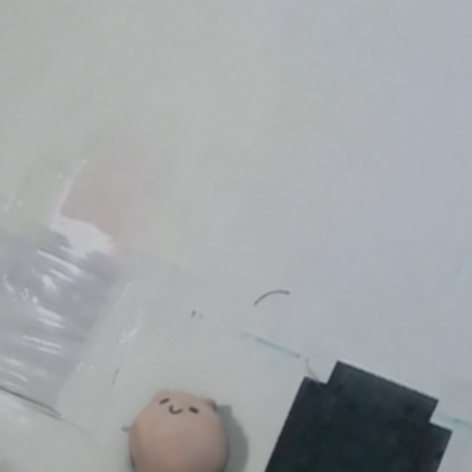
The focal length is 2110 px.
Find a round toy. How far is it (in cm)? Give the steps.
Position in the image: (177, 445)
Endpoints: (129, 443), (228, 443)
Size in pixels = 228 − 129 = 99 px
Physical size ≈ 9.3 cm
Depth = focal length × physical size / size in pixels = 2110 × 9.3 / 99 = 198.2 cm
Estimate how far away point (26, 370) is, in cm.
201.0
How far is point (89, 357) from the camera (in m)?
2.019
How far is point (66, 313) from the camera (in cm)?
203.4
